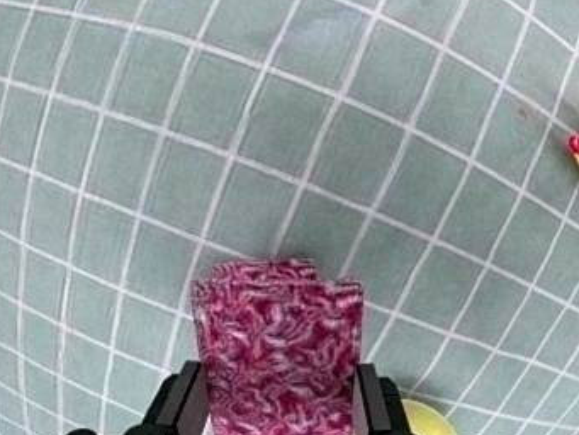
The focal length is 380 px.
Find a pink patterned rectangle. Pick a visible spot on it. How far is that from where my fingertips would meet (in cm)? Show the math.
Where the fingertips would meet: at (279, 388), depth: about 13.0 cm
Pink patterned rectangle: at (297, 395), depth: about 12.7 cm
Forward = object depth - fingertip depth = 12.7 - 13.0 = -0.3 cm
Right of the fingertips: about 0.7 cm
Down from the fingertips: about 0.1 cm
Distance = sqrt(forward^2 + right^2 + down^2) = sqrt((-0.3)^2 + 0.7^2 + 0.1^2) = 0.8 cm
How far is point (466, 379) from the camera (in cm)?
22.3
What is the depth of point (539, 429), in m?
0.245
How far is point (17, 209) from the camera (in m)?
0.182
